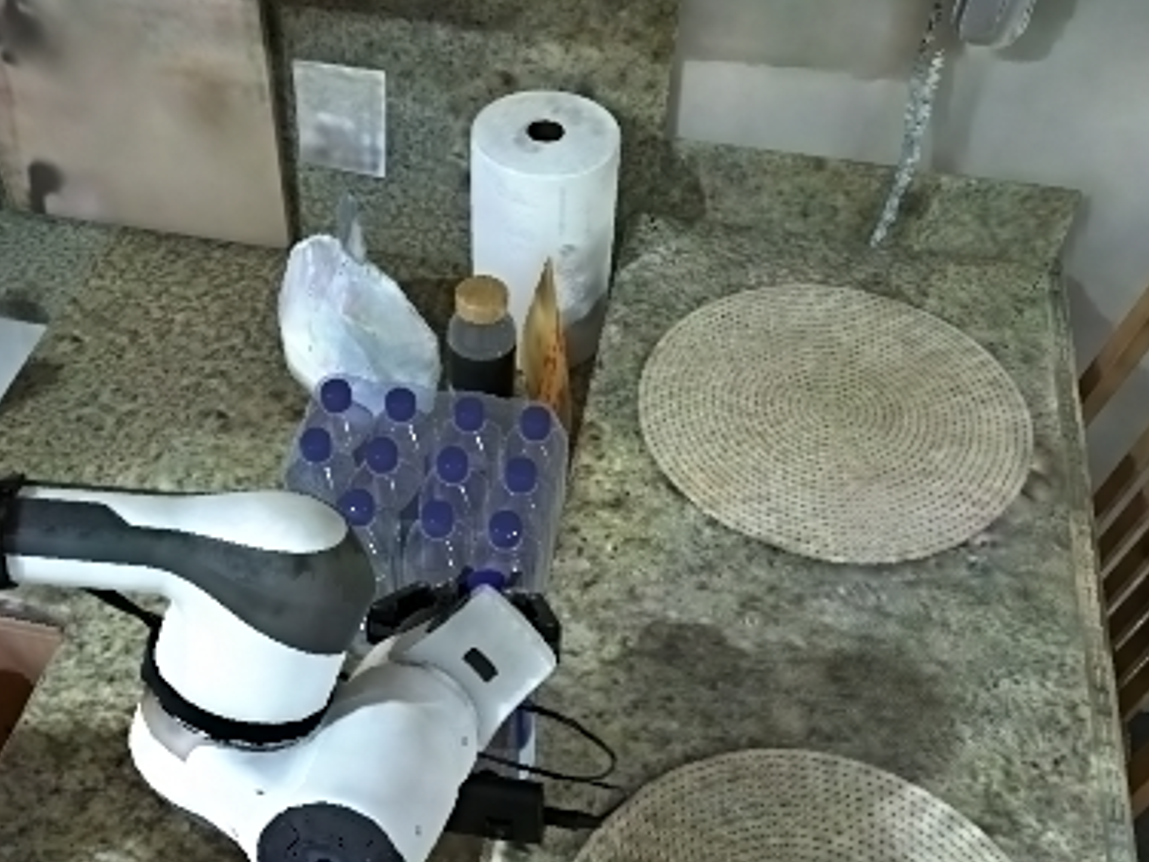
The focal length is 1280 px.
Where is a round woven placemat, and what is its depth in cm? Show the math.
Pixel: (820, 405)
Edge pixels: (640, 376), (1029, 473)
Size in pixels = √((1029 - 640)² + (473 - 376)²) = 401 px
Real size ≈ 39.1 cm
Depth = focal length × real size / size in pixels = 1280 × 39.1 / 401 = 124.8 cm
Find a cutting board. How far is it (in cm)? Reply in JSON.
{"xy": [181, 139], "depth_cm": 155.8}
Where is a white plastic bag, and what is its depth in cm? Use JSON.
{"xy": [322, 291], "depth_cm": 138.8}
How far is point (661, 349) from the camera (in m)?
1.357
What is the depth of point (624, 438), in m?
1.277
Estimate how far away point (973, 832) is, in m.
0.996
